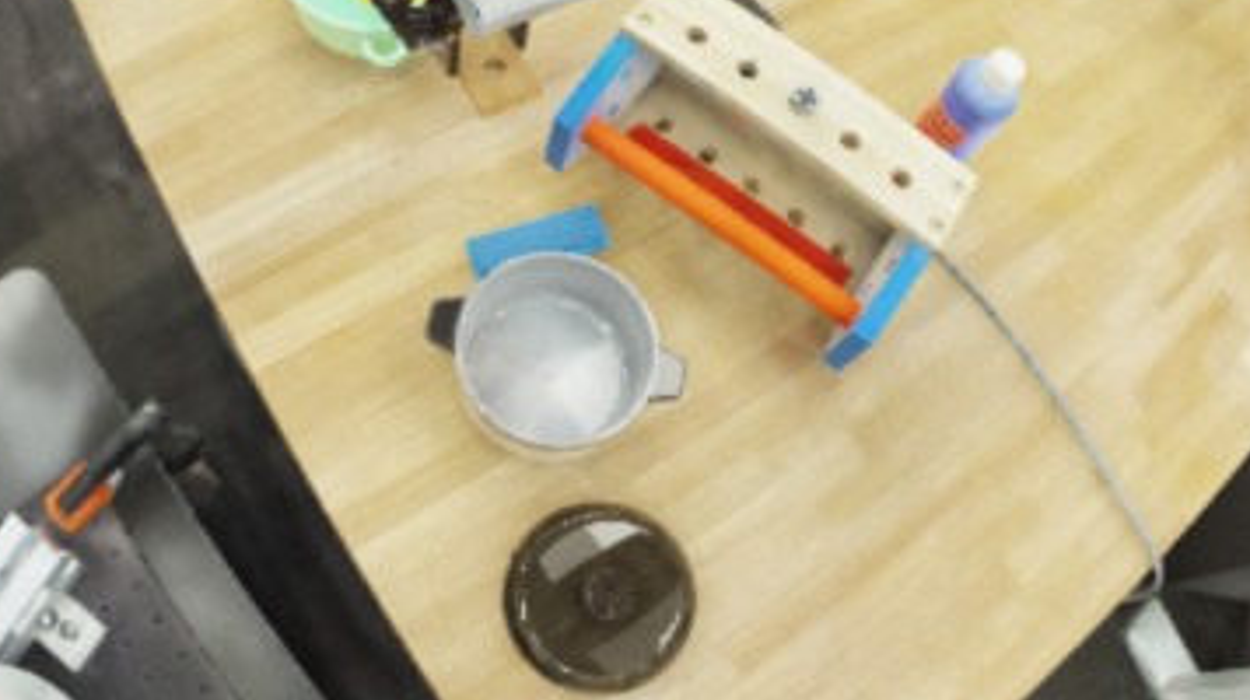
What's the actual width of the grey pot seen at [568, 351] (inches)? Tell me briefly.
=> It's about 5 inches across.
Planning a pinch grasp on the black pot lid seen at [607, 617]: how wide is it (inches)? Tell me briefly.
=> Just about 5 inches.
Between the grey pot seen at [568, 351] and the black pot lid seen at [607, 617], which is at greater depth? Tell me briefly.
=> The grey pot lies farther out.
